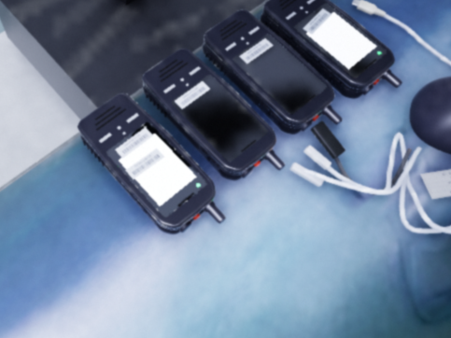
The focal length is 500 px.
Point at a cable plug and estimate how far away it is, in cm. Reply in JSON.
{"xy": [363, 7], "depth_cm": 49.9}
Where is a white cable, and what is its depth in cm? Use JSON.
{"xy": [444, 59], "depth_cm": 47.8}
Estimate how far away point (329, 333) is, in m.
0.379
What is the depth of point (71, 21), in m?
1.220
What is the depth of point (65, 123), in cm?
139.1
